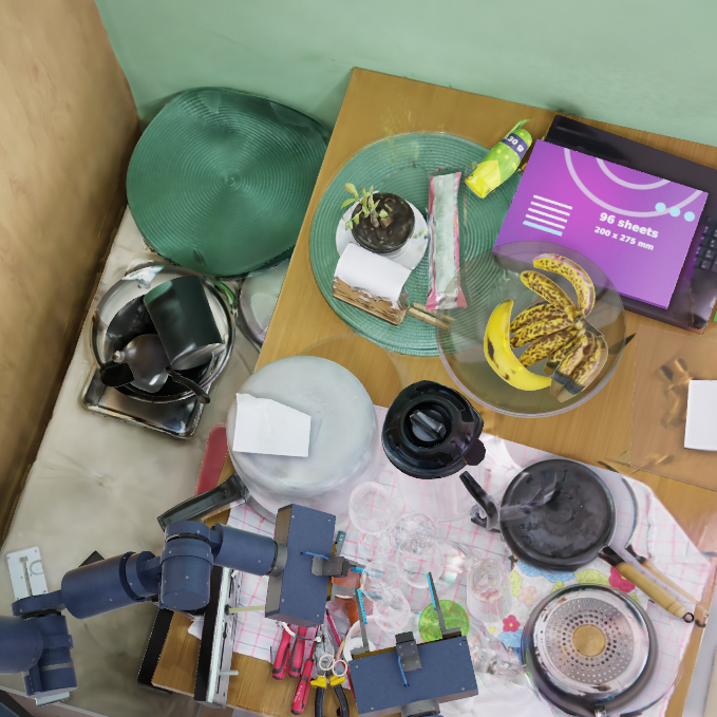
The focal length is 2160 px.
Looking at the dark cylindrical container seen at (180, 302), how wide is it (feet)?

Approximately 0.3 ft

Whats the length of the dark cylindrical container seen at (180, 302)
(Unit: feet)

Approximately 0.5 ft

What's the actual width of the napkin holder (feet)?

Approximately 0.4 ft

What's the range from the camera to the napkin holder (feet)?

Approximately 11.1 ft

